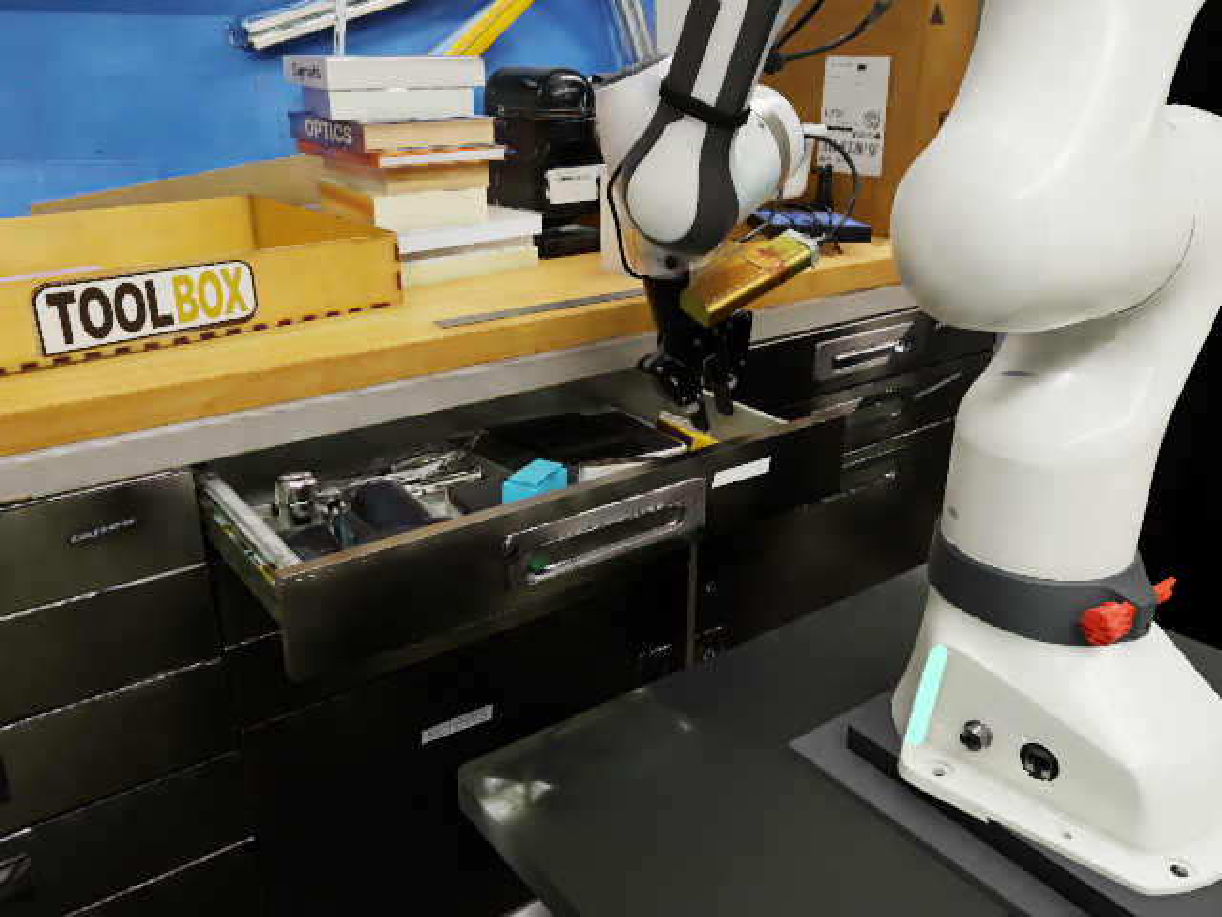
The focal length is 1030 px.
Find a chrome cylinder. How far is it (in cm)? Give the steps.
Location: (296, 512)
Endpoints: (293, 472), (302, 526)
Size in pixels = sqrt((302 - 293)^2 + (526 - 472)^2) = 55 px
Actual size ≈ 4.9 cm
Depth = focal length * actual size / size in pixels = 1030 * 4.9 / 55 = 91.8 cm
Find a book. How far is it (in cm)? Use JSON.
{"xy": [380, 128], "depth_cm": 111.3}
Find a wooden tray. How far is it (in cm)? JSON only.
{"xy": [304, 264], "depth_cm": 99.7}
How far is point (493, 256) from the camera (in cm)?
122.1
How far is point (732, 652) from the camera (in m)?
0.809
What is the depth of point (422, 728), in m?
1.103
